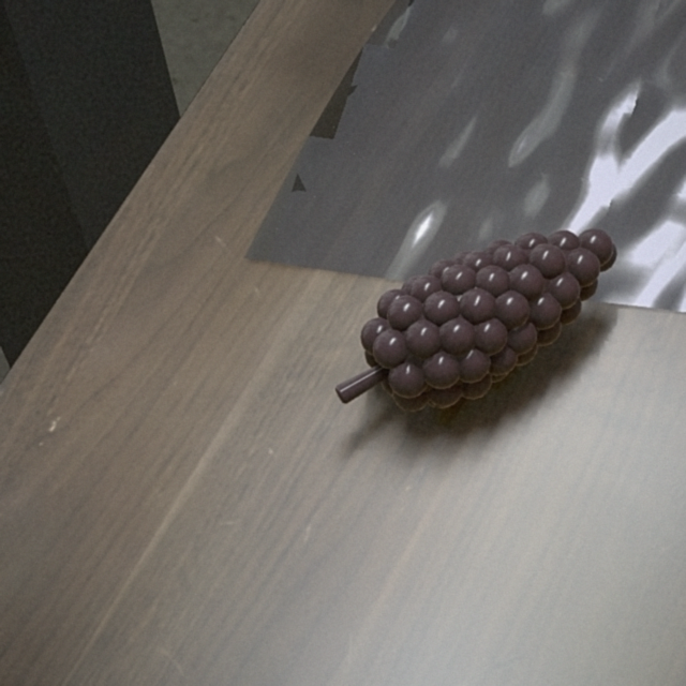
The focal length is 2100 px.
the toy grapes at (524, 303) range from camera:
93.5 cm
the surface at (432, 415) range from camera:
97.4 cm
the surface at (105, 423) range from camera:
98.7 cm
